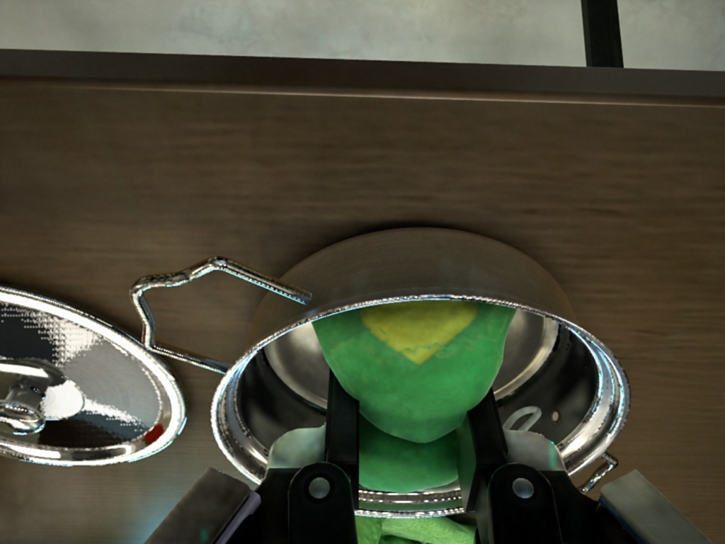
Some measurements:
The point at (668, 474) is less than 20 inches from camera, true? (yes/no)
Yes.
The point at (418, 506) is less than 10 inches from camera, true? (yes/no)
Yes.
The point at (323, 116) is less than 2 inches from camera, true? (yes/no)
No.
The point at (154, 41) is less than 20 inches from camera, true? (yes/no)
No.
The point at (158, 151) is less than 2 inches from camera, true? (yes/no)
No.
The point at (67, 327) is less than 9 inches from camera, true? (yes/no)
Yes.
Camera distance of the point at (567, 457)? Reply in plain English.
The depth is 5.6 inches.
